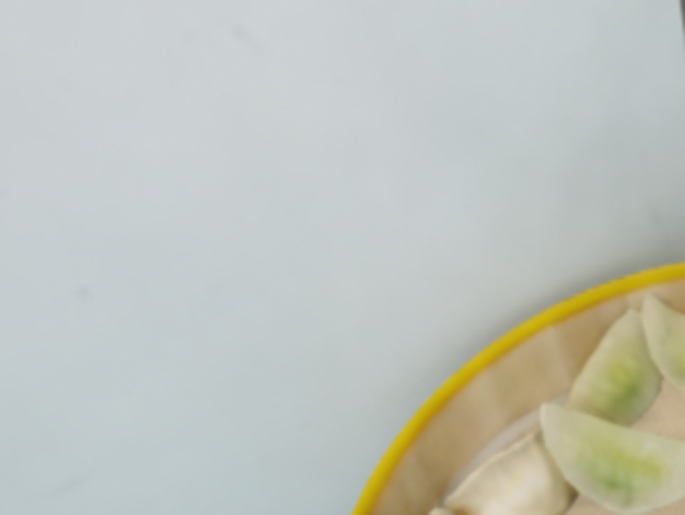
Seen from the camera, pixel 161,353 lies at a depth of 30cm.
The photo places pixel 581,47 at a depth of 26cm.
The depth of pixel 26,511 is 32cm.
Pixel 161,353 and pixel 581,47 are 21cm apart.
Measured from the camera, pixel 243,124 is 26cm away.
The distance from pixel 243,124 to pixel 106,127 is 5cm.
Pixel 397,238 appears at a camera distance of 28cm.
